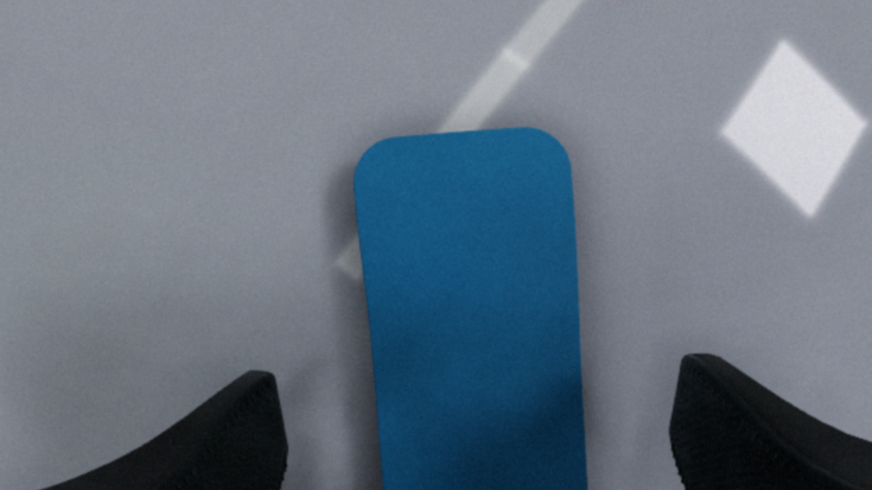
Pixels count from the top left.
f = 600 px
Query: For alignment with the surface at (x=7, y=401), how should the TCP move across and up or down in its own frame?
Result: The in-plane displacement from the gripper axis to the surface at (x=7, y=401) amounts to 0.149 meters left and 0.029 meters down.
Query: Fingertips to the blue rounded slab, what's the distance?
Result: Measured from the fingertips, the blue rounded slab is 0.025 meters away.
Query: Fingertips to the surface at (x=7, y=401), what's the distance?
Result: Measured from the fingertips, the surface at (x=7, y=401) is 0.154 meters away.
